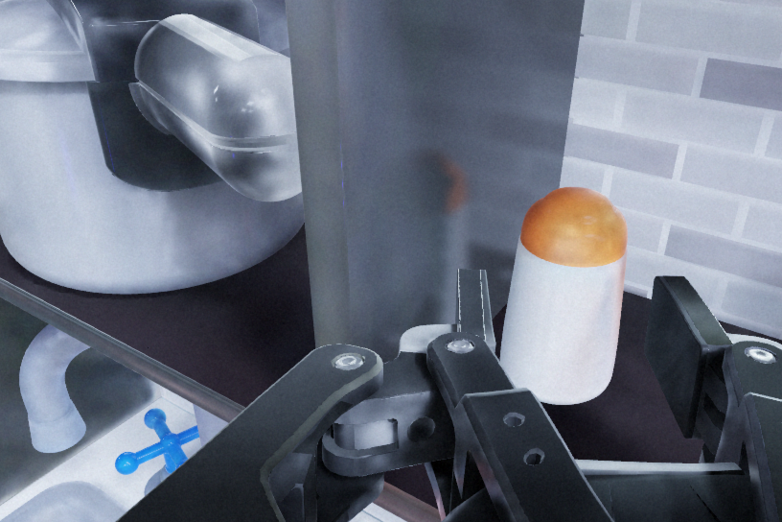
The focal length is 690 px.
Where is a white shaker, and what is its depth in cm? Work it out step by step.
Pixel: (548, 357)
Edges: (550, 403), (581, 187)
Apparent span = √((581 − 550)² + (403 − 187)²) = 218 px
Real span ≈ 6.2 cm
Depth = focal length × real span / apparent span = 690 × 6.2 / 218 = 19.6 cm
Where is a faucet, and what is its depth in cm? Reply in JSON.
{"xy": [50, 422], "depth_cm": 31.8}
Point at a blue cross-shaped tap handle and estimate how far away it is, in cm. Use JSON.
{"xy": [126, 465], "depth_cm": 37.2}
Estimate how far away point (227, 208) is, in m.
0.236
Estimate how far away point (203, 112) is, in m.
0.156
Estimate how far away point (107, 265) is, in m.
0.231
